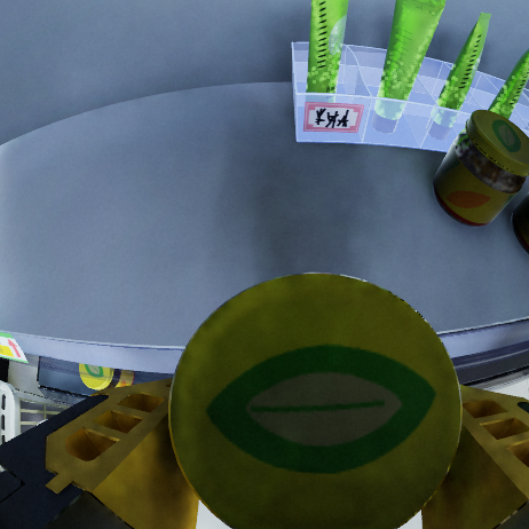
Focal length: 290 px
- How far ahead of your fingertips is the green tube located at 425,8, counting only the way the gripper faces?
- approx. 14.6 cm
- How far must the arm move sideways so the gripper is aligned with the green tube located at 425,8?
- right: 8.3 cm
